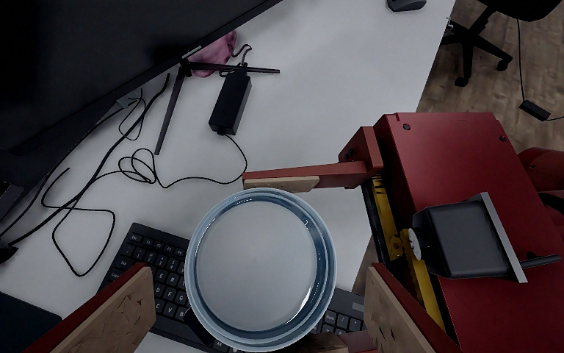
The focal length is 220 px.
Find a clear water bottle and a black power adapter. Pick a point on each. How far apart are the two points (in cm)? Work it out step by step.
Clear water bottle: at (259, 258), depth ≈ 7.6 cm
Black power adapter: at (235, 90), depth ≈ 46.3 cm
Gap in the image plane ≈ 23.0 cm
Depth gap = 46.3 − 7.6 = 38.7 cm
Total distance = √(gap in the image plane² + depth gap²) = √(23.0² + 38.7²) = 45.0 cm
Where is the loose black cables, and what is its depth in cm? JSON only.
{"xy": [76, 196], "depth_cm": 40.5}
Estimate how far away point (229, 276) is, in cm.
7.4
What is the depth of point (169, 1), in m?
0.32
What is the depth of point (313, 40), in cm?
56.9
